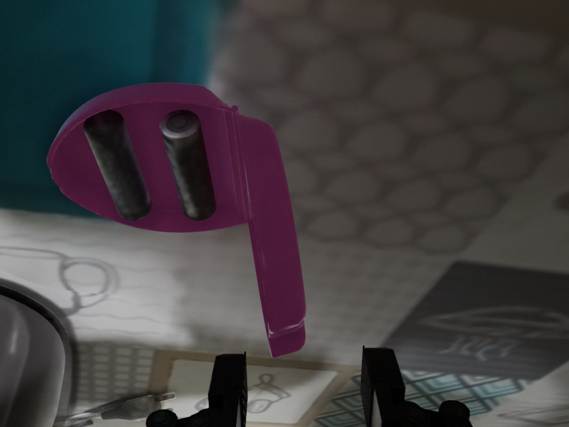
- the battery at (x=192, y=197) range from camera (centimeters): 22
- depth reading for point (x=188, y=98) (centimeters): 18
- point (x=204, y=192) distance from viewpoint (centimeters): 22
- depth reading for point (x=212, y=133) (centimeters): 21
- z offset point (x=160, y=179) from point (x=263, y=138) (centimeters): 6
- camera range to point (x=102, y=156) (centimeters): 20
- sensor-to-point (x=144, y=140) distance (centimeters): 21
